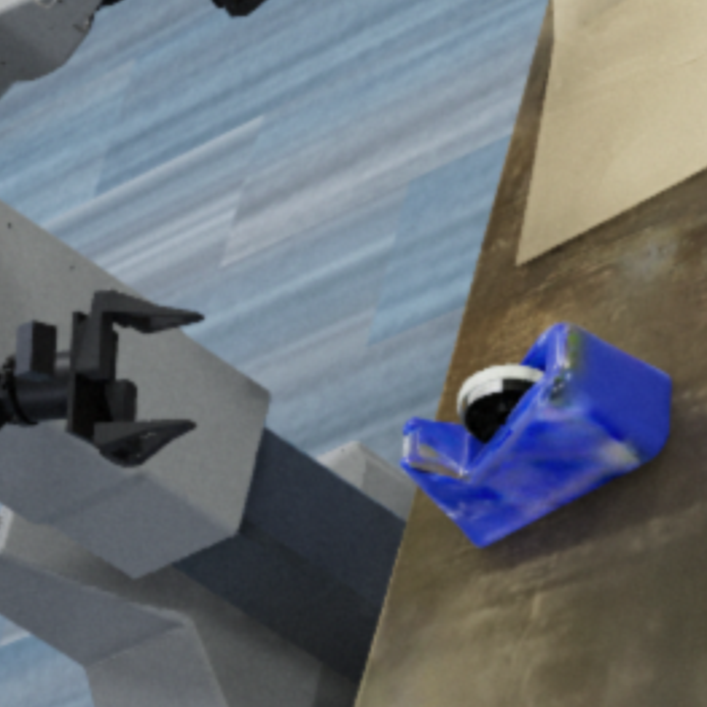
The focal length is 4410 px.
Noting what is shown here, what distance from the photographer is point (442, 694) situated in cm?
339.2

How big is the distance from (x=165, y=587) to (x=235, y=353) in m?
1.263

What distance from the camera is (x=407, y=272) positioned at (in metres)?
5.324

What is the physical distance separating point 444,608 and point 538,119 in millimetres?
495

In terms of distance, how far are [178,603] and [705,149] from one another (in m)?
0.999

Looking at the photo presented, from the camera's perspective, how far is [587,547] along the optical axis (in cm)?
334.8

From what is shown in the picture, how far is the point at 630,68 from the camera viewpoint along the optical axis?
3.660 meters

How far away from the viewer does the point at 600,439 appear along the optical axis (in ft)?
10.942

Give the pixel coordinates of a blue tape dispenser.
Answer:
(536,469)

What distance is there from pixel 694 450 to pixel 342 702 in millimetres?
1090

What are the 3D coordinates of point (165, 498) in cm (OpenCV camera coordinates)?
(-17.3, 13.3, 404.6)

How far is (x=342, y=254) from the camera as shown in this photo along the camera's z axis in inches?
215.35

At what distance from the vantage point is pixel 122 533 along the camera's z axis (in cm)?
411.0

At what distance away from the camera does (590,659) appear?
3268mm

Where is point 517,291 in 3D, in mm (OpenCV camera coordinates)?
(134, -51, 3617)
